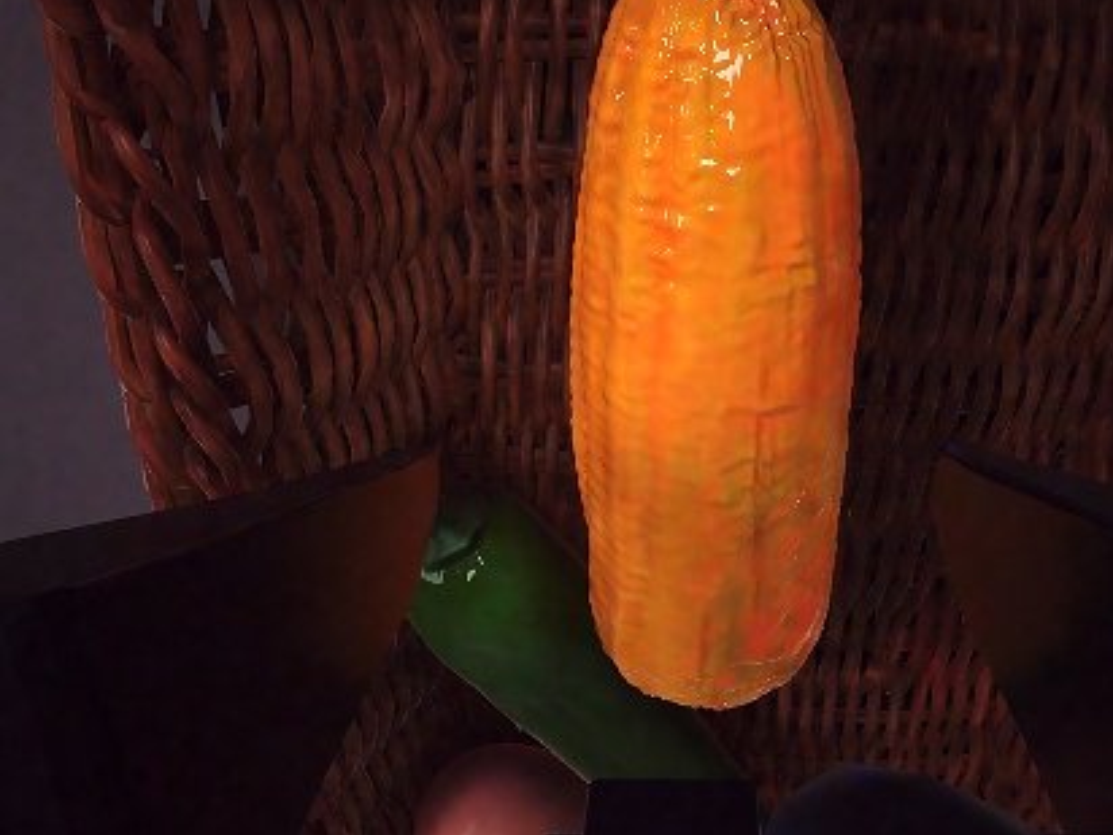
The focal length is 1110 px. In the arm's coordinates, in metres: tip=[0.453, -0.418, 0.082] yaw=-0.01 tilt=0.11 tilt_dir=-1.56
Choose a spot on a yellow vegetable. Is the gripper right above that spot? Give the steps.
Yellow vegetable: at (771, 193)
Where the gripper would land: (678, 408)
Gap right in the picture ≈ 0.013 m
Gap up in the picture ≈ 0.032 m
Picture right, in the arm's axes = (cos(yaw), sin(yaw)) = (cos(-0.01), sin(-0.01)) = (1.000, -0.010)
Picture up, in the arm's axes = (-sin(yaw), cos(yaw)) = (0.010, 1.000)
Move = gap right * picture right + gap up * picture up = 0.013 * (1.000, -0.010) + 0.032 * (0.010, 1.000) = (0.013, 0.032) m
Goal = tip + move = (0.453, -0.418) + (0.013, 0.032) = (0.466, -0.386) m
Distance to move = sqrt(0.013^2 + 0.032^2) = 0.035 m
Lined up (within 0.02 m)? 0.035 >= 0.02, so no
